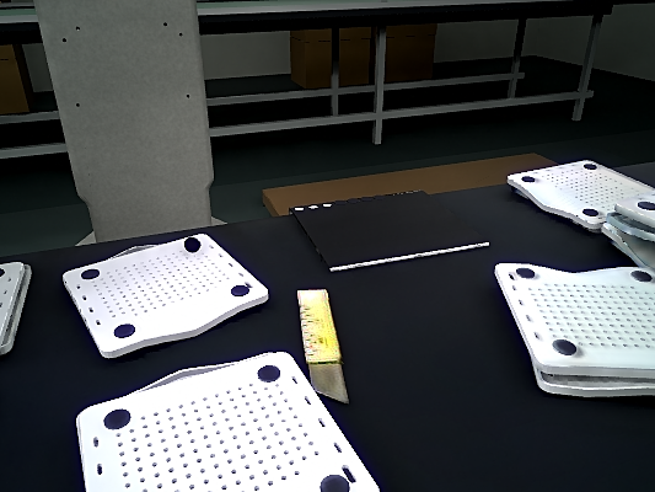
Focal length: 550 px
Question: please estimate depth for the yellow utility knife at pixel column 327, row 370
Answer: The scene depth at the yellow utility knife at pixel column 327, row 370 is 292 millimetres.

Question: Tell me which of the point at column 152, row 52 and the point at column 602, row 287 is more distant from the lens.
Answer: Seen from the camera, of the point at column 152, row 52 and the point at column 602, row 287 the further one is the point at column 152, row 52.

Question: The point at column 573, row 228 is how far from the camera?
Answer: The scene depth at the point at column 573, row 228 is 452 millimetres.

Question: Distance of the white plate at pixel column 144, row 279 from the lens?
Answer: The distance between the camera and the white plate at pixel column 144, row 279 comes out to 356 millimetres.

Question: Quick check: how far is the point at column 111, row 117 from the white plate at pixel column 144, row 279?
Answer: Between the point at column 111, row 117 and the white plate at pixel column 144, row 279, the distance is 419 millimetres.

